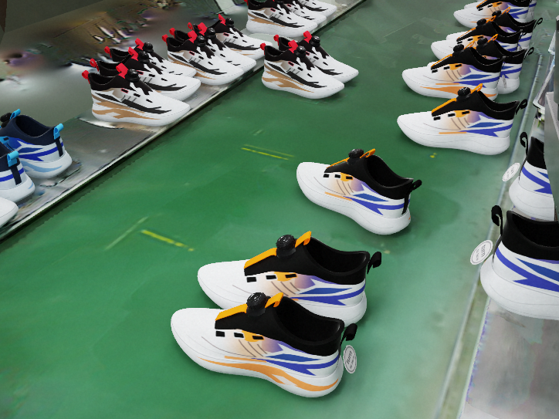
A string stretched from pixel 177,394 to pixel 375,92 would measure 1.1 m.
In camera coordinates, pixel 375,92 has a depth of 1.5 m.
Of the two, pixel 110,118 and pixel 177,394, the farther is pixel 110,118.
